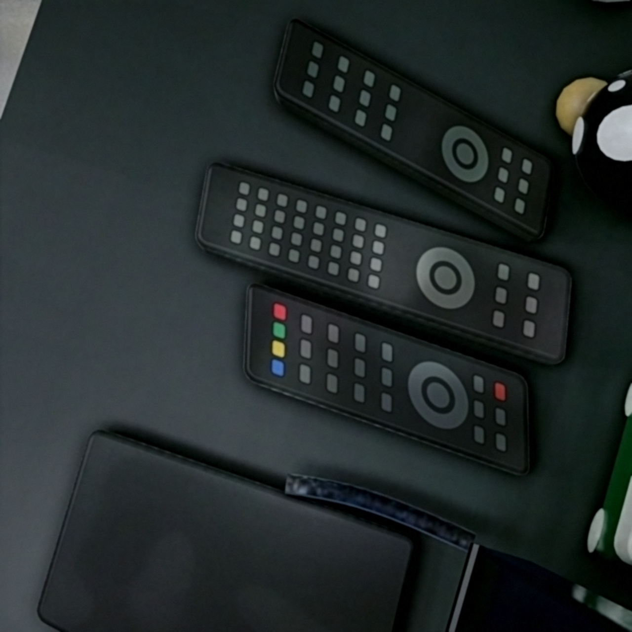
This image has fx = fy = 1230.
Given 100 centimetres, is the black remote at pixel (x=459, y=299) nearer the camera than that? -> yes
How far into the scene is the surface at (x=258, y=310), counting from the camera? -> 62.5 centimetres
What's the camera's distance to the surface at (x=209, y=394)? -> 64.0 centimetres
